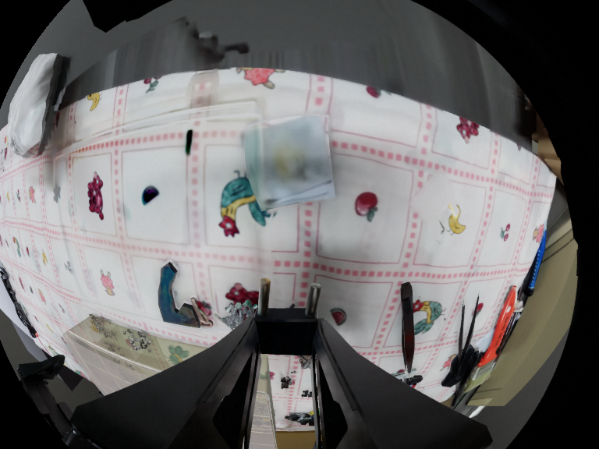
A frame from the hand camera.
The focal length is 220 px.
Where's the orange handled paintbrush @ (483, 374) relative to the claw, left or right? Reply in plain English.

The orange handled paintbrush @ (483, 374)? right.

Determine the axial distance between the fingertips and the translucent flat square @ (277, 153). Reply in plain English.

Roughly 0.054 m ahead of the tips.

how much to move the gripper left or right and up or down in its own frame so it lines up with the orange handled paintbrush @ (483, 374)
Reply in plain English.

You'd move 0.272 m right and 0.189 m down.

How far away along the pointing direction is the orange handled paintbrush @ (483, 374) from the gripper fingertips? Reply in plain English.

Close to 0.039 m.

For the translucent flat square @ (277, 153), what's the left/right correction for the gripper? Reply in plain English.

It comes to 0.005 m left.

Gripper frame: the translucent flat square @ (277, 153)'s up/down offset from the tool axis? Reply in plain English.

Should be 0.076 m up.

